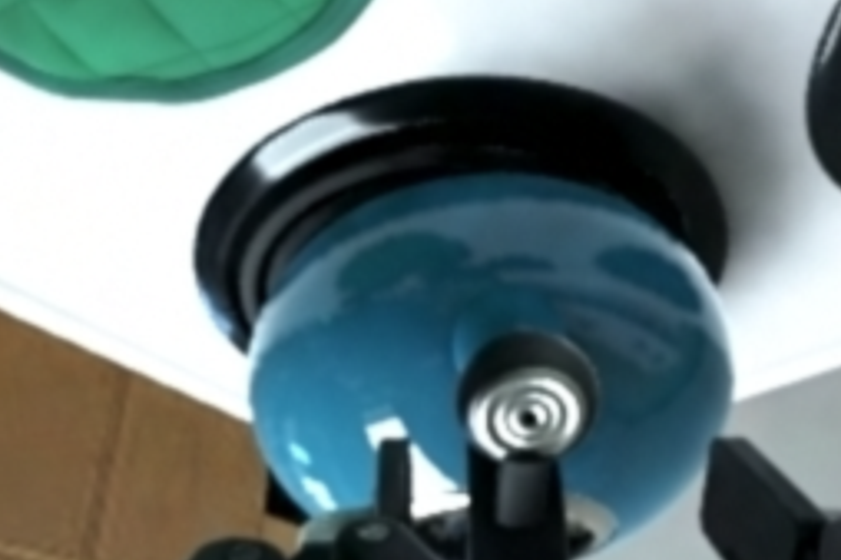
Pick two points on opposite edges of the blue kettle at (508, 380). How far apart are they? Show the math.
Actual size ≈ 17.1 cm
Edge pixels: (291, 260), (694, 483)
Size in pixels = √((694 - 291)² + (483 - 260)²) = 461 px
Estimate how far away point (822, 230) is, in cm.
33.5
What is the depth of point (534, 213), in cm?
25.8
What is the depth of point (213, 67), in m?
0.264
